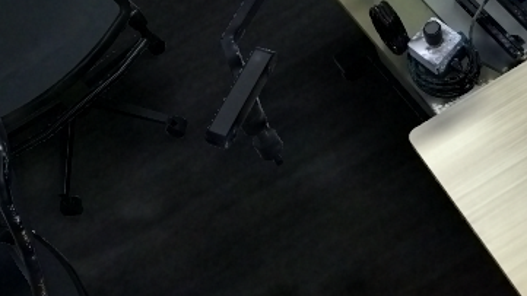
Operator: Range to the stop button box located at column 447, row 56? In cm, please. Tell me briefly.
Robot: 180 centimeters or so.
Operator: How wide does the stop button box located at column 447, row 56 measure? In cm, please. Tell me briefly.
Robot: Looks like 11 centimeters.
